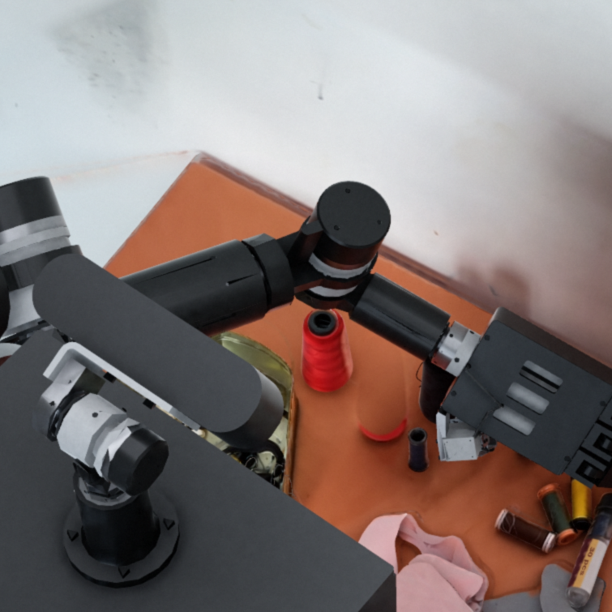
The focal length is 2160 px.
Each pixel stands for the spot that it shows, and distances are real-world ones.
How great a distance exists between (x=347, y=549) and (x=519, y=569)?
0.831 meters

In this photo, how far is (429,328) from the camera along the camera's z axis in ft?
6.600

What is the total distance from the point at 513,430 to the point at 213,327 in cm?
31.4

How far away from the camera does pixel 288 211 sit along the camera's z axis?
238.8 cm

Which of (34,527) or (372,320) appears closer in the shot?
(34,527)

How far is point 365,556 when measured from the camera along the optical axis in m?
1.313

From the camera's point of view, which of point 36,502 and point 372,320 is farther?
point 372,320

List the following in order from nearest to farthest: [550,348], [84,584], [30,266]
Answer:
1. [84,584]
2. [30,266]
3. [550,348]

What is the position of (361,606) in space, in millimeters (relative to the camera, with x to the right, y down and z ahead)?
(33, 180, 1294)

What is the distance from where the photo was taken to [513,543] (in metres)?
2.137

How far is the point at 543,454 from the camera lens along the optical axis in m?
2.033

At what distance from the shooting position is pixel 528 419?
6.674 feet

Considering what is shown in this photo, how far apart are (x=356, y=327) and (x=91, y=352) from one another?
1.087 metres

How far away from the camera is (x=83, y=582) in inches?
51.59

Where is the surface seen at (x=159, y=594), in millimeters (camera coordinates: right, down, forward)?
(-88, 174, 1304)

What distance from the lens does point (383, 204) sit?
194.5 centimetres

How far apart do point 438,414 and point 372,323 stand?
10.7cm
